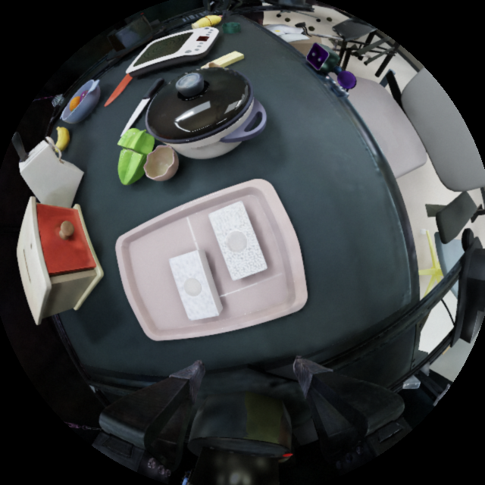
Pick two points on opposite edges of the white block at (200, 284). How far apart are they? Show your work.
Real size ≈ 4.0 cm
Edge pixels: (178, 292), (213, 280)
Size in pixels = sqrt((213 - 178)^2 + (292 - 280)^2) = 37 px
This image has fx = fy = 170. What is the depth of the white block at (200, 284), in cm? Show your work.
Distance from the camera = focal length * real size / size in pixels = 170 * 4.0 / 37 = 18.4 cm
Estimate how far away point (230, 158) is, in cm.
19.0
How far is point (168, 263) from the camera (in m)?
0.196
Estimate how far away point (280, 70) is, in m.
0.180
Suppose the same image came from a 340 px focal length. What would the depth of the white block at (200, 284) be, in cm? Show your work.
Distance from the camera = focal length * real size / size in pixels = 340 * 4.0 / 37 = 36.8 cm
